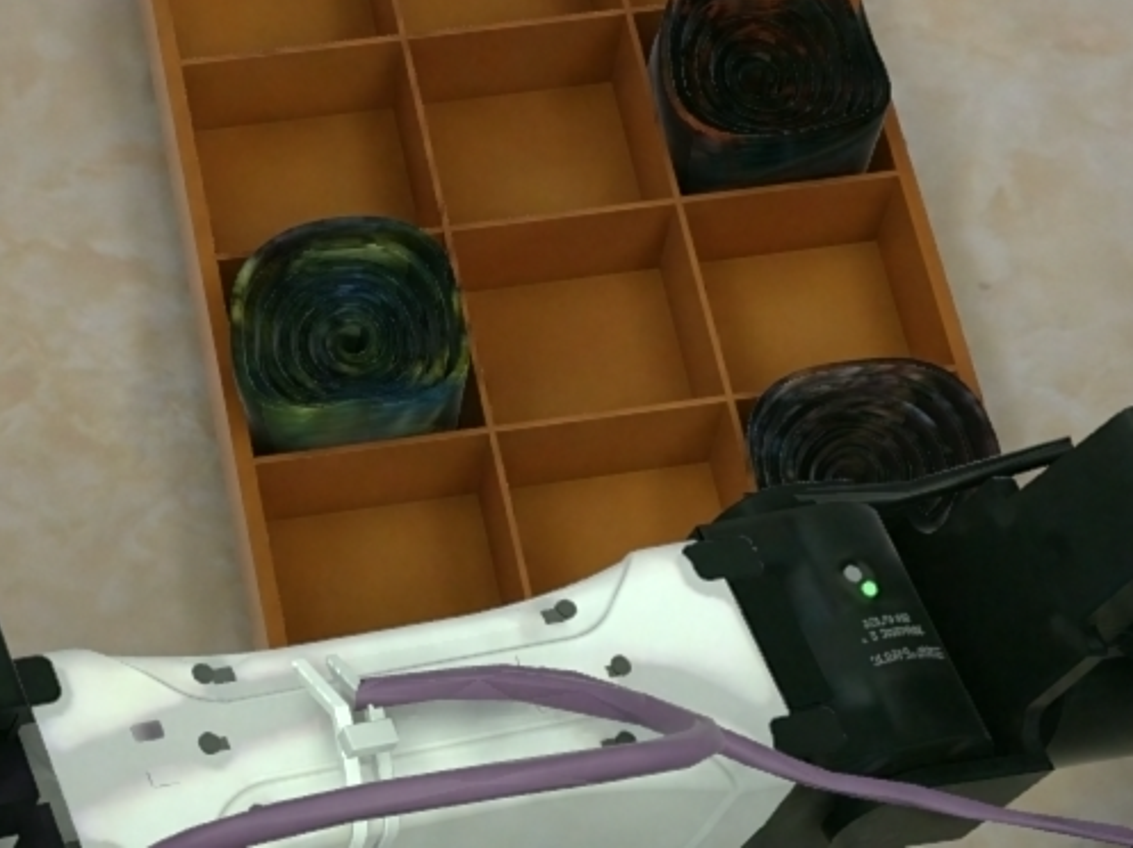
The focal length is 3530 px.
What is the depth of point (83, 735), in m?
0.742
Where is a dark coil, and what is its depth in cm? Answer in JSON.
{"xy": [742, 80], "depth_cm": 131.3}
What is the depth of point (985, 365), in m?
1.313
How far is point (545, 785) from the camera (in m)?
0.638
